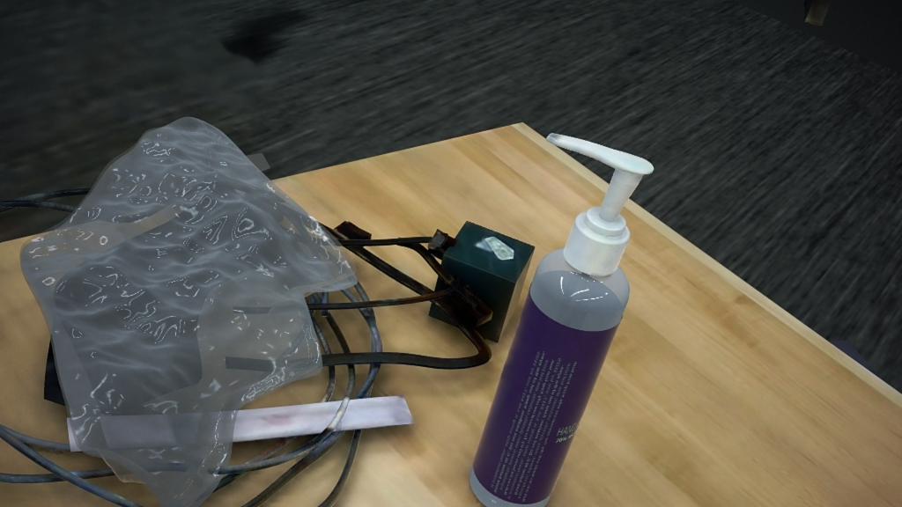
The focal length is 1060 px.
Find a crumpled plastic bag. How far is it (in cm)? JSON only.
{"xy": [191, 300], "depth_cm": 56.3}
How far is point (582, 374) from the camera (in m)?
0.513
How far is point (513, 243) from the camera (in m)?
0.700
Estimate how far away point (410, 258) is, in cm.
75.0
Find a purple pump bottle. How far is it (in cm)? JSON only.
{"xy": [530, 385], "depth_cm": 52.0}
